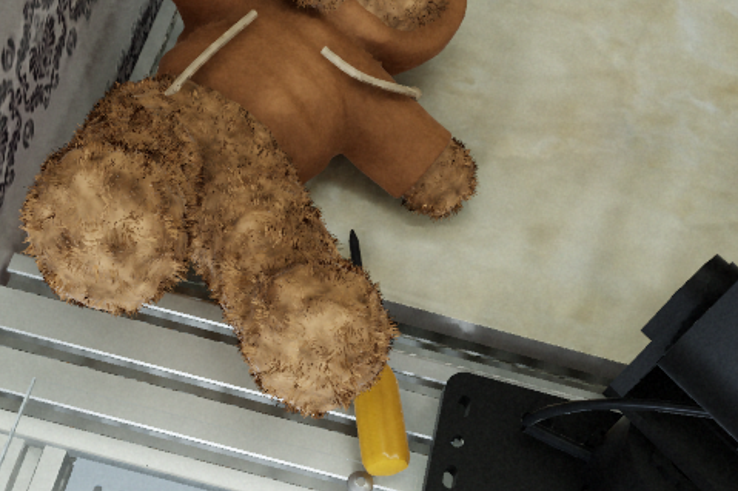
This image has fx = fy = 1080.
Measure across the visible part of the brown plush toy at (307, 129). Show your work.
Actual size ~ 17.4 cm
Opposite edges: (141, 79), (480, 182)
Size in pixels = sqrt((480 - 141)**2 + (182 - 79)**2) = 354 px
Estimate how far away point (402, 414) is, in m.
0.495
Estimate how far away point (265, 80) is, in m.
0.499
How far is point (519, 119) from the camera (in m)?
0.597
